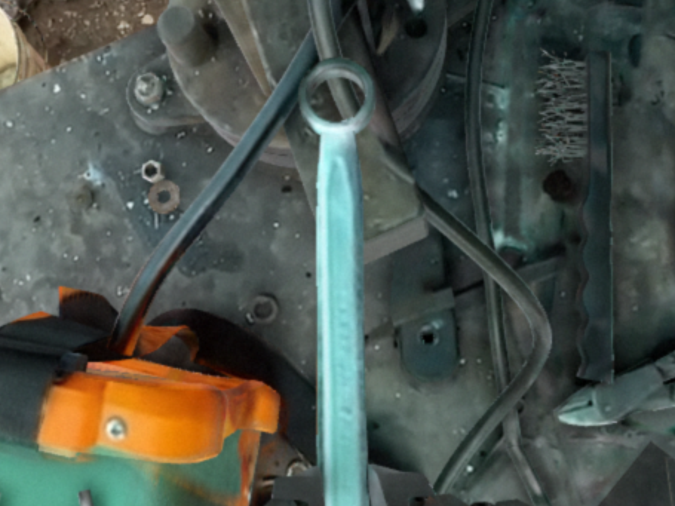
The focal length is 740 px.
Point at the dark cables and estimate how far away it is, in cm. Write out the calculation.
Position in the image: (134, 312)
Edge pixels: (110, 350), (314, 41)
Size in pixels = √((314 - 110)² + (350 - 41)²) = 370 px
True size ≈ 16.2 cm
Depth = focal length · true size / size in pixels = 740 · 16.2 / 370 = 32.4 cm
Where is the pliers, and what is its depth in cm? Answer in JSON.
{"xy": [579, 407], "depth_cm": 42.7}
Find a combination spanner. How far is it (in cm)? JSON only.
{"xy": [334, 229], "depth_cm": 23.4}
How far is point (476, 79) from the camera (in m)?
0.452
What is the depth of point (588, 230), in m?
0.431
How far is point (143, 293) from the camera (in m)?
0.329
